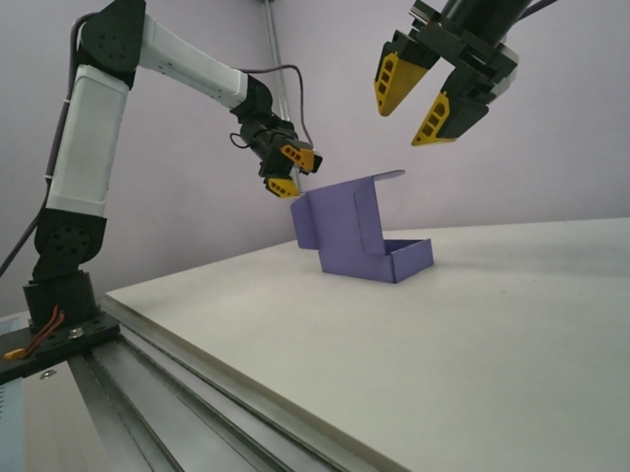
Query: How far away from the viewer does point (x=344, y=225) sit, in m? Roughly is fine.
Result: It's 0.39 m away.
Query: Given point (x=312, y=31) and point (x=309, y=298), return the one closer to the camera.
Result: Point (x=309, y=298) is nearer the lens.
Query: Is the camera more than 0.9 m away from the purple box at (x=338, y=216)? Reply YES or NO.
Result: NO
Query: point (x=493, y=314) vs point (x=605, y=245), which is further away
Result: Point (x=605, y=245) is deeper.
Query: Is it point (x=302, y=344) or point (x=242, y=7) that's closer to the camera?
Result: That would be point (x=302, y=344).
